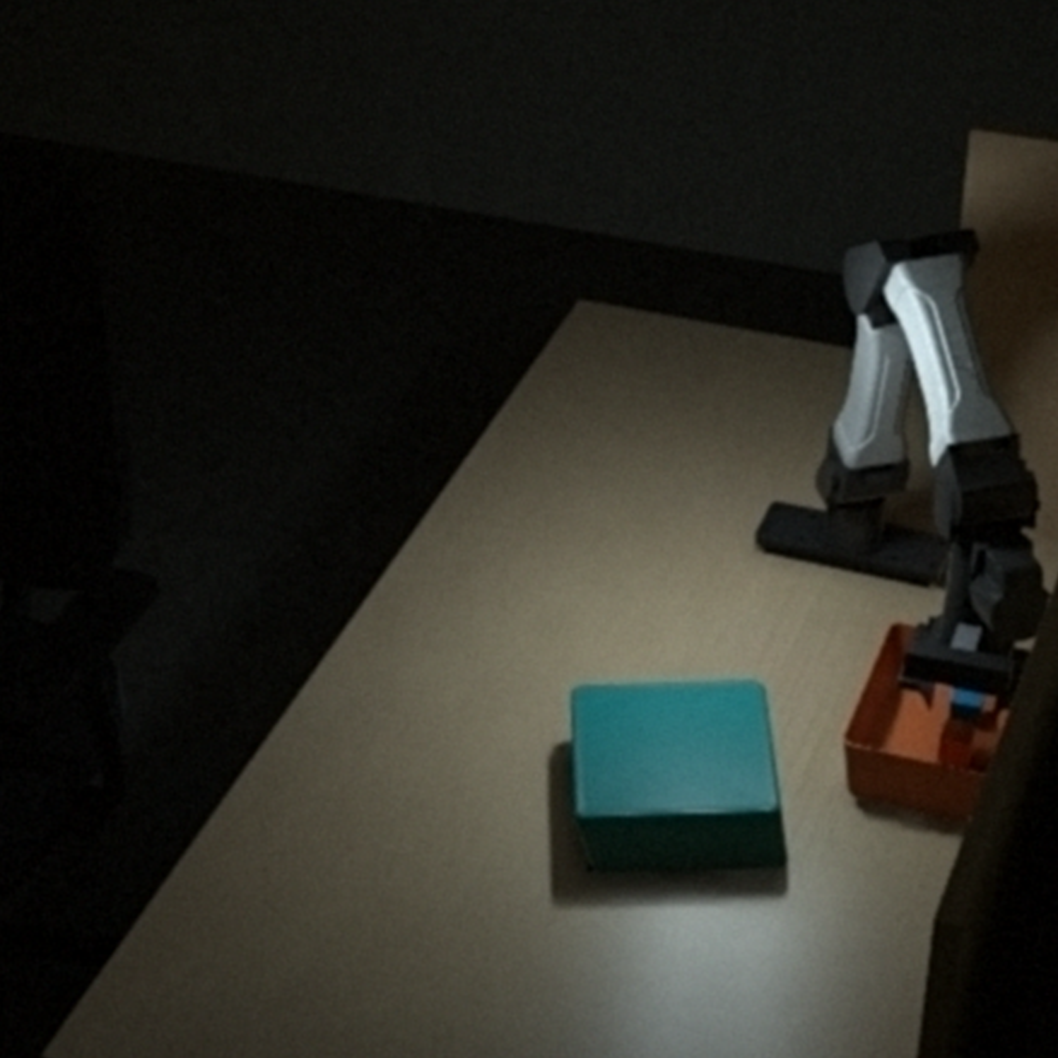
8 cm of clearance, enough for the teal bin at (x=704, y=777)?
No.
